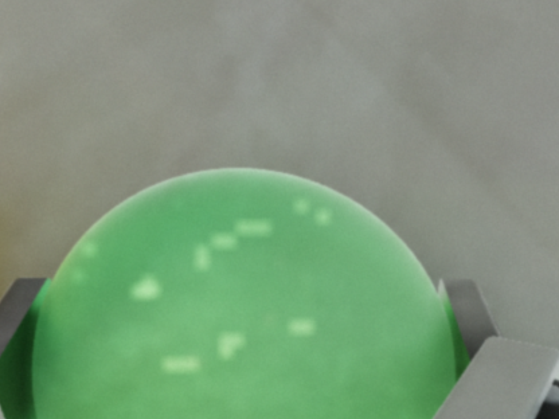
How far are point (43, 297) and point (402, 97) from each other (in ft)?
0.364

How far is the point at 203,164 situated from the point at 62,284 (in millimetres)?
90

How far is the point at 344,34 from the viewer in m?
0.258

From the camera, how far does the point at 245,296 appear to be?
14.0cm

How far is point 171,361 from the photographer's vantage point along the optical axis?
13.9 centimetres

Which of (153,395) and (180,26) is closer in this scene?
(153,395)

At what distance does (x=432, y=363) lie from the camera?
149 millimetres

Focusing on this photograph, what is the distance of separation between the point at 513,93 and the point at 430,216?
4.0cm

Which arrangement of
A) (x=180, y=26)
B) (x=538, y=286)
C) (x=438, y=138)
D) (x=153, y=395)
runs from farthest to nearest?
(x=180, y=26) → (x=438, y=138) → (x=538, y=286) → (x=153, y=395)

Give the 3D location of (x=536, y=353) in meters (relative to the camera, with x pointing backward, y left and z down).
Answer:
(-0.124, -0.032, 0.018)

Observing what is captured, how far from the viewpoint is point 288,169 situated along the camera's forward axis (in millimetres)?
237

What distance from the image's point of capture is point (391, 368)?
0.471ft

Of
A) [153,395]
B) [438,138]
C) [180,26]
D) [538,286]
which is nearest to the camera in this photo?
[153,395]

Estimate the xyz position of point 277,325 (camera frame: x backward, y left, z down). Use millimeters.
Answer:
(-139, 0, 16)

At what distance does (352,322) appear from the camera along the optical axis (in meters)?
0.142

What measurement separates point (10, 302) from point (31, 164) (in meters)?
0.095

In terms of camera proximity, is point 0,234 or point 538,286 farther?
point 0,234

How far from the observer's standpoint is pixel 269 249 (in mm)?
144

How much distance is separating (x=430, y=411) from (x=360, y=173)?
0.093m

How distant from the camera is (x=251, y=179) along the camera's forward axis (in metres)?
0.159

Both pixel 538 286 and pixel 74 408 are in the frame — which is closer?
pixel 74 408

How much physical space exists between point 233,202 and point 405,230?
0.080 metres

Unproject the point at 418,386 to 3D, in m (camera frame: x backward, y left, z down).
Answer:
(-0.146, -0.020, 0.026)
